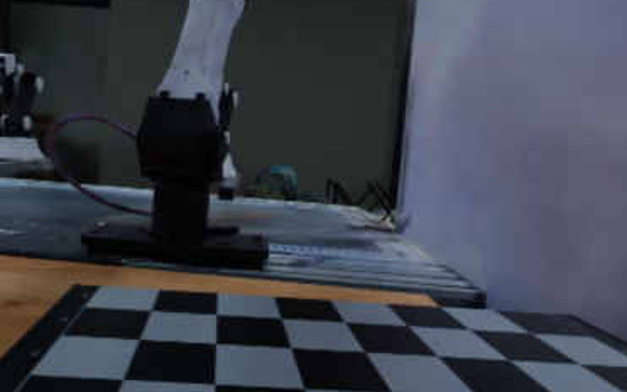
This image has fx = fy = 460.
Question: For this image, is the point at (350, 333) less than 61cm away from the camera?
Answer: Yes

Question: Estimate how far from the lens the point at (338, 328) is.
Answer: The depth is 25.4cm.

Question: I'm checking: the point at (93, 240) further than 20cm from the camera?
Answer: Yes

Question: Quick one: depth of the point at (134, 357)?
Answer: 19.1cm or so.

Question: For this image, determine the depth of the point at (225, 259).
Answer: Looks like 47.6cm.

